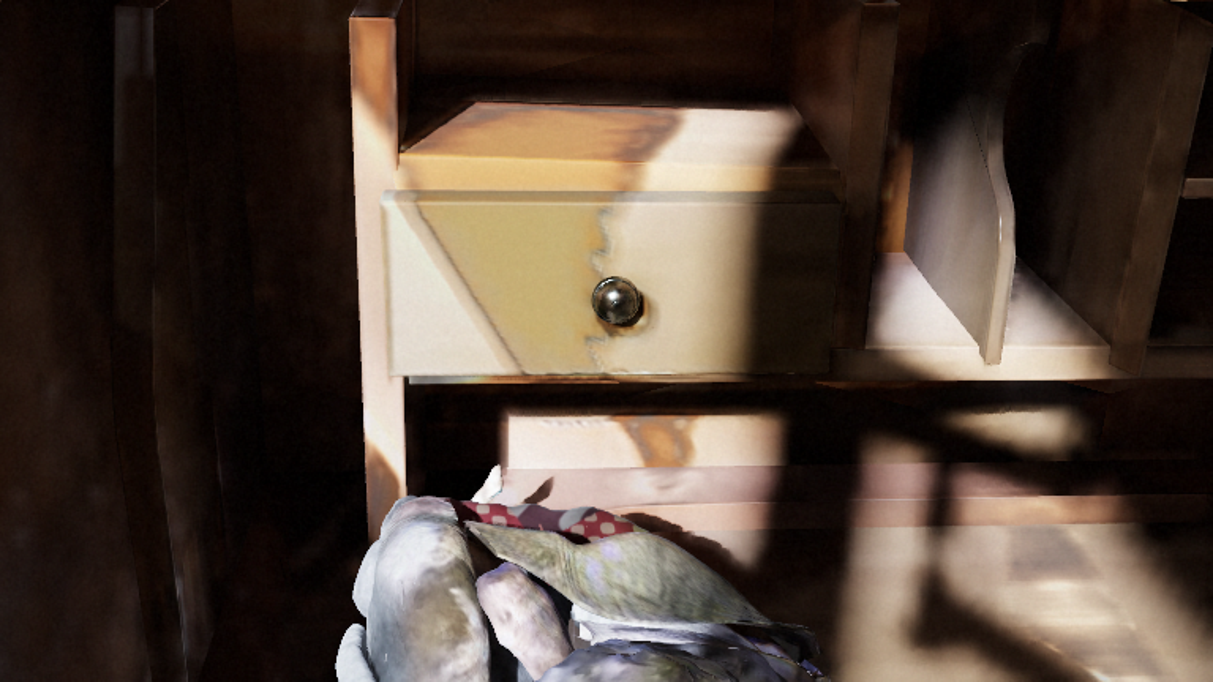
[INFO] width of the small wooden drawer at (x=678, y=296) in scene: 3.3 inches
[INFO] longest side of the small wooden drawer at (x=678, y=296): 7.8 inches
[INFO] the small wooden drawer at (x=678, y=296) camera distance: 22.7 inches
